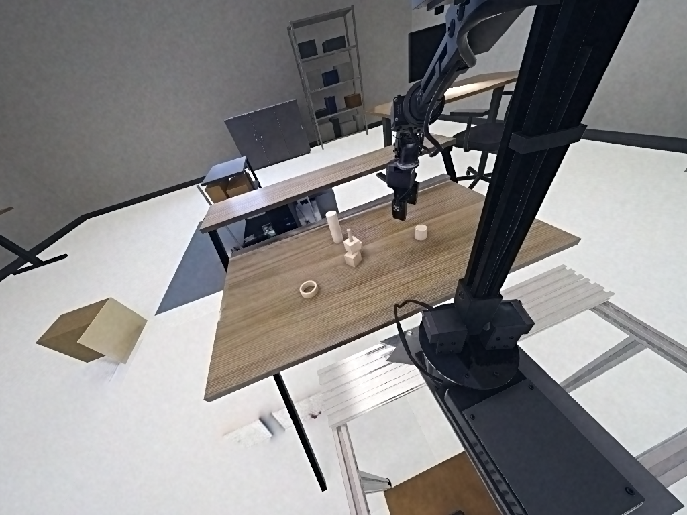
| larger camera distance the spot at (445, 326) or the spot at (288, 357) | The spot at (288, 357) |
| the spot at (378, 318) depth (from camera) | 39.6 centimeters |
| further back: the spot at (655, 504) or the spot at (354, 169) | The spot at (354, 169) |
